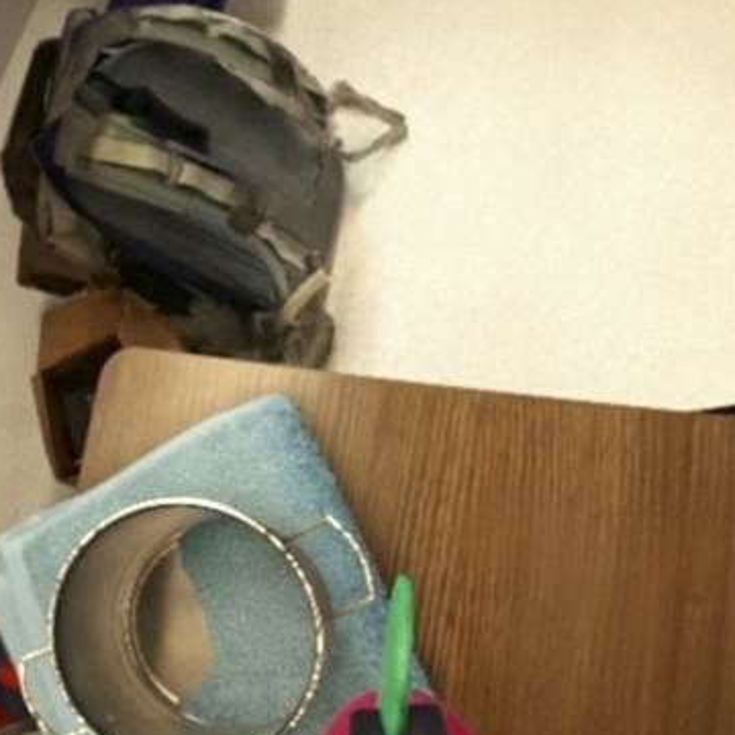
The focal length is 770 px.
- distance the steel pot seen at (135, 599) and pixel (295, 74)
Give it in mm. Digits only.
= 751
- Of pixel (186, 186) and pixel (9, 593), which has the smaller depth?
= pixel (9, 593)
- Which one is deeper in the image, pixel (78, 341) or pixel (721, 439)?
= pixel (78, 341)
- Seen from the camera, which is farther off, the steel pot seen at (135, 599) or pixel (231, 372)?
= pixel (231, 372)
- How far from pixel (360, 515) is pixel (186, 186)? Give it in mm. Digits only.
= 519
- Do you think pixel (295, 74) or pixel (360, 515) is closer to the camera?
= pixel (360, 515)
